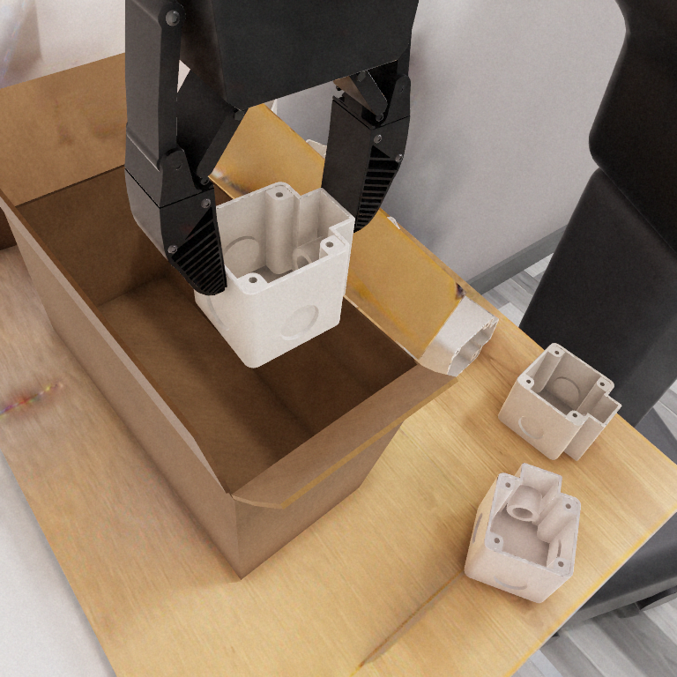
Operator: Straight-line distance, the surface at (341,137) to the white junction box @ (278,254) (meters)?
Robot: 0.073 m
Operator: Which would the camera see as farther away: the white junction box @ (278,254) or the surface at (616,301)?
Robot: the surface at (616,301)
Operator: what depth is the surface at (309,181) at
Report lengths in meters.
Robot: 0.441 m
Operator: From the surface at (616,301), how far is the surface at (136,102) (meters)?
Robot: 0.608 m
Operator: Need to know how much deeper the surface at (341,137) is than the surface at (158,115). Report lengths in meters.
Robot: 0.083 m
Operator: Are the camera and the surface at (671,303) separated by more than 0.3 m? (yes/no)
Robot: yes
